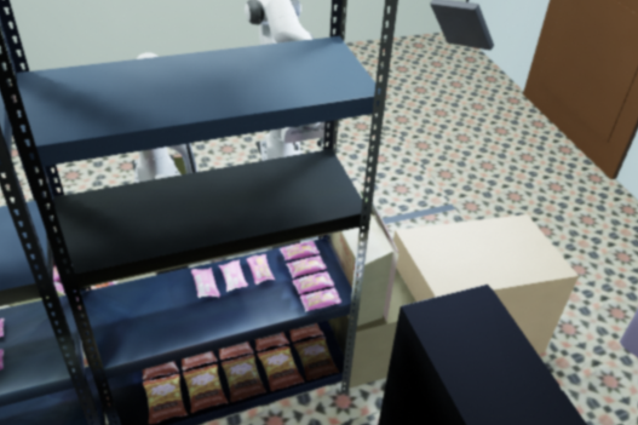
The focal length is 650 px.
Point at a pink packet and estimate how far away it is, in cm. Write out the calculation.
Position in the image: (315, 264)
Opposite edges: (289, 270), (321, 262)
Size in pixels = √((321 − 289)² + (270 − 262)²) = 33 px
Physical size ≈ 12.4 cm
Depth = focal length × physical size ÷ size in pixels = 650 × 12.4 ÷ 33 = 244.2 cm
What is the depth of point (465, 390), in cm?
182.8
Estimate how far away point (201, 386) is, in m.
2.420
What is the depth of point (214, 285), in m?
2.268
